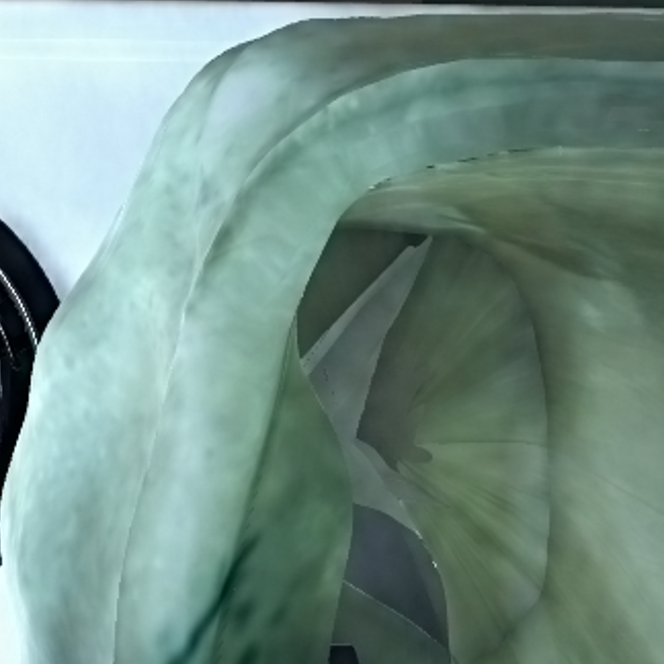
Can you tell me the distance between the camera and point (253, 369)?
0.121m

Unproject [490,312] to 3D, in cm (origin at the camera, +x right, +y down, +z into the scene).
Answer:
(6.0, -1.0, 33.5)

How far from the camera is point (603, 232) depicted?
0.237 meters

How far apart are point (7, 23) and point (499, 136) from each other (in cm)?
23.8

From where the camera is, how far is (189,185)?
130 mm

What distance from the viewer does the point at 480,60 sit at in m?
0.111

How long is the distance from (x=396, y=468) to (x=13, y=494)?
0.683 ft

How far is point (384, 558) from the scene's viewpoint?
8.61 inches

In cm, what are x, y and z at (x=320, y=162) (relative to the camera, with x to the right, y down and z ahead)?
(-0.2, -2.5, 11.8)

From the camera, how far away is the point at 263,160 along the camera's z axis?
114mm

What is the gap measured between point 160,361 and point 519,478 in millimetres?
246

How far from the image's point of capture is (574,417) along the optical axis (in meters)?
0.324

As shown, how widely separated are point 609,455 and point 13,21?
0.881 feet

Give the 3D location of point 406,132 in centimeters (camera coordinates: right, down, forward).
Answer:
(1.0, -3.0, 11.8)

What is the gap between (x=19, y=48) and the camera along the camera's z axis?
0.288 meters

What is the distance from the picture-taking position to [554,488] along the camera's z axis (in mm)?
345
